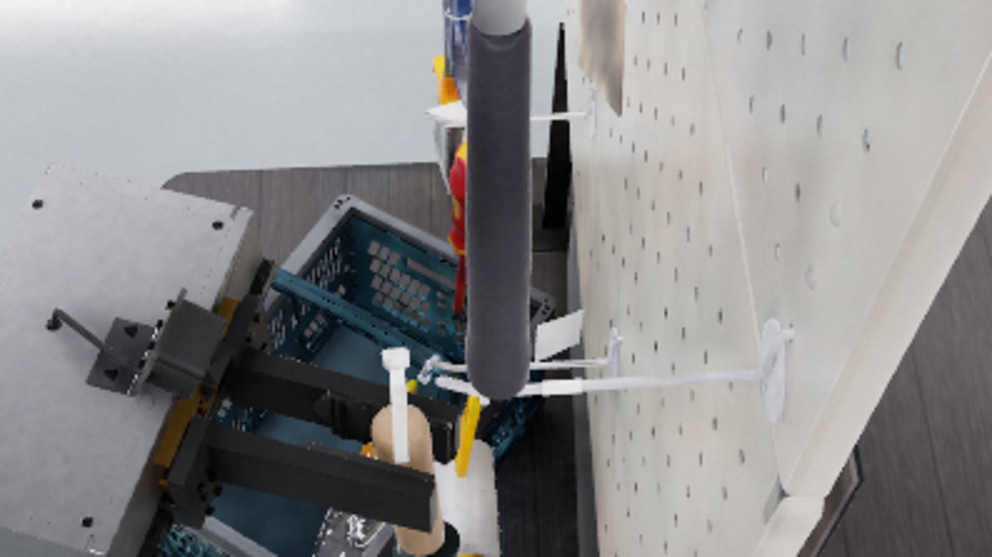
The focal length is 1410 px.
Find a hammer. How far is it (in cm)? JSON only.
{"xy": [505, 148], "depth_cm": 33.6}
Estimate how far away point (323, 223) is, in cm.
112.1
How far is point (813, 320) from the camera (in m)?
0.392
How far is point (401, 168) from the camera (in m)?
1.332
